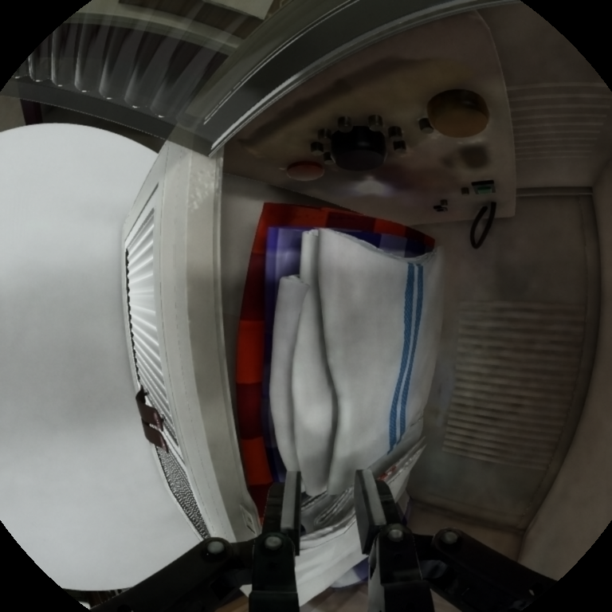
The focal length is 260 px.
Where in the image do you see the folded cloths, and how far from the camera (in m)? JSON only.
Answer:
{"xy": [393, 334], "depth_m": 0.127}

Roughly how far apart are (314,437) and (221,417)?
4.4cm

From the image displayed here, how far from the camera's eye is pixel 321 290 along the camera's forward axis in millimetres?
92

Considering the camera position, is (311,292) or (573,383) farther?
(573,383)

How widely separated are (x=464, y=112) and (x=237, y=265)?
13.9 cm

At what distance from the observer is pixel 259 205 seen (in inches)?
6.21

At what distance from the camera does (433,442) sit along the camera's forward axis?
0.297 metres

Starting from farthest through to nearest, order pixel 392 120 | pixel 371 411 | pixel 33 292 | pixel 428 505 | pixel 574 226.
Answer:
1. pixel 428 505
2. pixel 33 292
3. pixel 574 226
4. pixel 371 411
5. pixel 392 120

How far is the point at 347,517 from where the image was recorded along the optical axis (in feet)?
0.408

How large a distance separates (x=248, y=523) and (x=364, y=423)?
9.1 cm

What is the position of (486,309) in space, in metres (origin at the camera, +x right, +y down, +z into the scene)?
(0.208, 0.004, 0.246)

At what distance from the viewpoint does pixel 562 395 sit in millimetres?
174

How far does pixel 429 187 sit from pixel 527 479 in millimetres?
372

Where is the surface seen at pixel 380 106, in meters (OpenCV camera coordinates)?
(0.029, -0.078, 0.076)

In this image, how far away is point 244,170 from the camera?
0.137 meters

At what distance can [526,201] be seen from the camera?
19.5 cm

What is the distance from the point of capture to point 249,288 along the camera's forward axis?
0.124 m

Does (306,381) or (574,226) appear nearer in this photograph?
(306,381)
